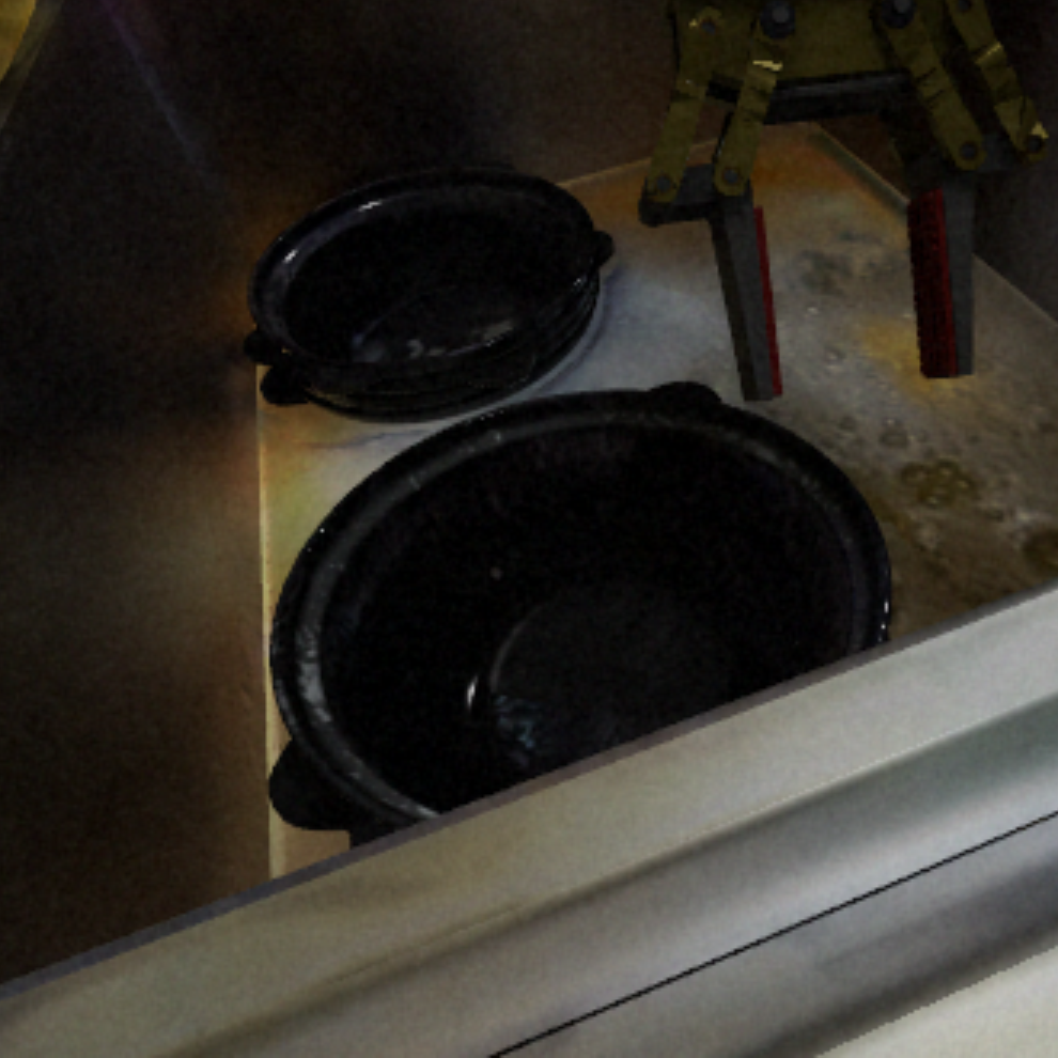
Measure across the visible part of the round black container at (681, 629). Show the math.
Real size ≈ 10.1 cm
Edge pixels: (503, 619), (746, 653)
Size in pixels = √((746 − 503)² + (653 − 619)²) = 245 px
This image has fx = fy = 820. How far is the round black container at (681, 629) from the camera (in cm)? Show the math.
Depth = focal length × real size / size in pixels = 820 × 10.1 / 245 = 33.8 cm
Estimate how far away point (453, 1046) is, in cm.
8.8
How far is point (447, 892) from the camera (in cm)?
9.5
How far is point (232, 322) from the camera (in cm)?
46.1
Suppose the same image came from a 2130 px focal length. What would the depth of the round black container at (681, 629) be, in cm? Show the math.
Depth = focal length × real size / size in pixels = 2130 × 10.1 / 245 = 87.8 cm
